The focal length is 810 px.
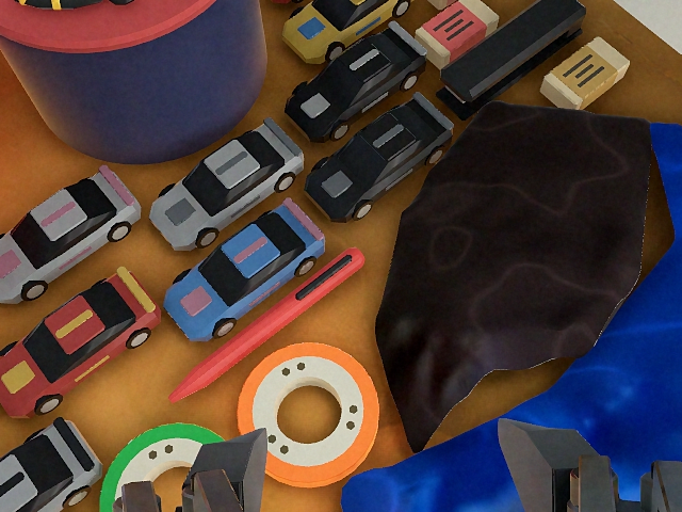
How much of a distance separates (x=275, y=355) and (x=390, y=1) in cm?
17.9

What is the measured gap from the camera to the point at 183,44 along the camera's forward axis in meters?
0.300

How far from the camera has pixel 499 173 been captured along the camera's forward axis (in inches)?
13.10

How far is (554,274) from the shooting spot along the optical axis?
0.304 metres

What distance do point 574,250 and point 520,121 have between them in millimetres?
67

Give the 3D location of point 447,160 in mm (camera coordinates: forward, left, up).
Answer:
(342, -45, 40)

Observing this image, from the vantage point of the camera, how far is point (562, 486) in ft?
0.552

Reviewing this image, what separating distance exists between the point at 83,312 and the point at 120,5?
0.113 m

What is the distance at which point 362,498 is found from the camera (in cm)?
28.5

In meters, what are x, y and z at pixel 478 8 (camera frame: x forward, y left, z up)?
(0.379, -0.064, 0.116)

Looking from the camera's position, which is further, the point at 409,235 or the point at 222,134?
the point at 222,134

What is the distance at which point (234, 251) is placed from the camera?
0.318m

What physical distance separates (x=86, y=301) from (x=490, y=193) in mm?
164

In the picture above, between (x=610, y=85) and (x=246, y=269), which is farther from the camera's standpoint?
(x=610, y=85)

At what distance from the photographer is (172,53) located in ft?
0.986

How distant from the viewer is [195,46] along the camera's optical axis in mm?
305

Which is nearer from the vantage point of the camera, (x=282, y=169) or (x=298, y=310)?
(x=298, y=310)
